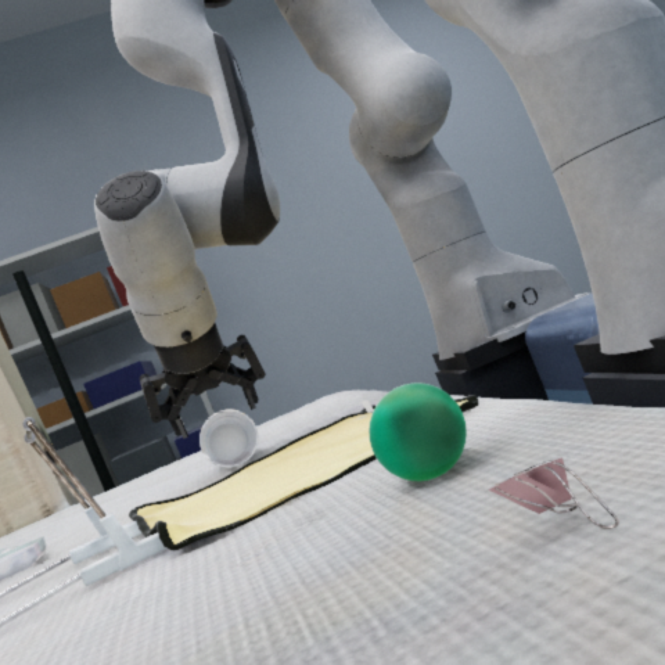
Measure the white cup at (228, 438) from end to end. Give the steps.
Real size ≈ 7.3 cm
Opposite edges: (208, 459), (249, 418)
Apparent size = √((249 - 208)² + (459 - 418)²) = 58 px
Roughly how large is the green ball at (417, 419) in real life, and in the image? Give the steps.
Real size ≈ 6.1 cm
Opposite edges: (417, 382), (417, 480)
Apparent size = 480 - 382 = 98 px
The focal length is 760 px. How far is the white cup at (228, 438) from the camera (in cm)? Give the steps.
Depth = focal length · real size / apparent size = 760 · 7.3 / 58 = 95.7 cm
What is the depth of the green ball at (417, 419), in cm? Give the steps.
Depth = focal length · real size / apparent size = 760 · 6.1 / 98 = 47.3 cm
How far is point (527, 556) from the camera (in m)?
0.294
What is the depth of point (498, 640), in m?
0.238
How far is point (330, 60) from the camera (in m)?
0.995
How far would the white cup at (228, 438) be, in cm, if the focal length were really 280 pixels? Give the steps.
Depth = focal length · real size / apparent size = 280 · 7.3 / 58 = 35.2 cm
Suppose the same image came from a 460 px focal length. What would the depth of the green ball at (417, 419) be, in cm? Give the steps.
Depth = focal length · real size / apparent size = 460 · 6.1 / 98 = 28.6 cm
